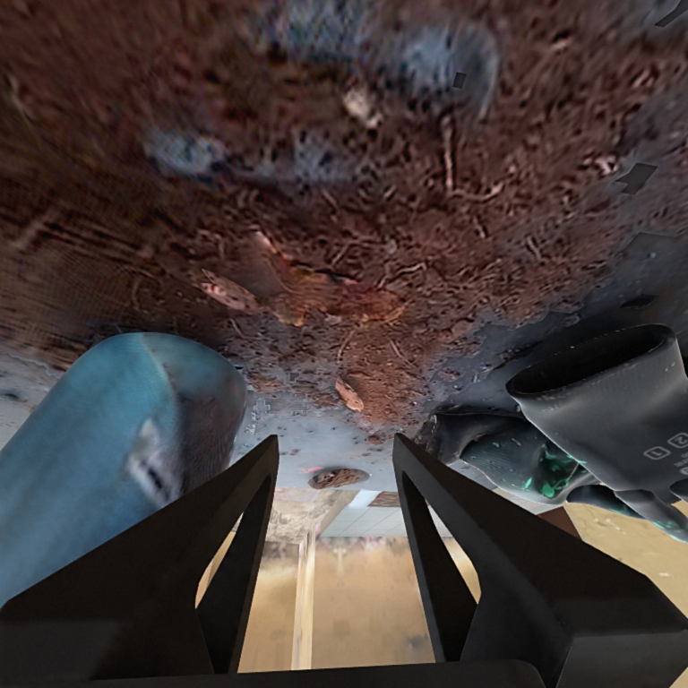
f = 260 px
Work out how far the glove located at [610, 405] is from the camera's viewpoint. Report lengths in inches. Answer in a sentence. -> The camera sees the glove located at [610, 405] at a depth of 5.7 inches.
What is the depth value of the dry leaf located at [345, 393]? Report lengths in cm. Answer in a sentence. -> The dry leaf located at [345, 393] sits 17.3 centimetres from the camera.
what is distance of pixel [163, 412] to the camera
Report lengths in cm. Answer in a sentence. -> The depth of pixel [163, 412] is 10.5 centimetres.
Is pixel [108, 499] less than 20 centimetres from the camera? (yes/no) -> yes
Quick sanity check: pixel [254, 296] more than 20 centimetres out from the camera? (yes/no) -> no
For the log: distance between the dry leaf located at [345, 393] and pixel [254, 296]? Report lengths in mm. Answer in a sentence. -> The actual distance between the dry leaf located at [345, 393] and pixel [254, 296] is close to 89 millimetres.
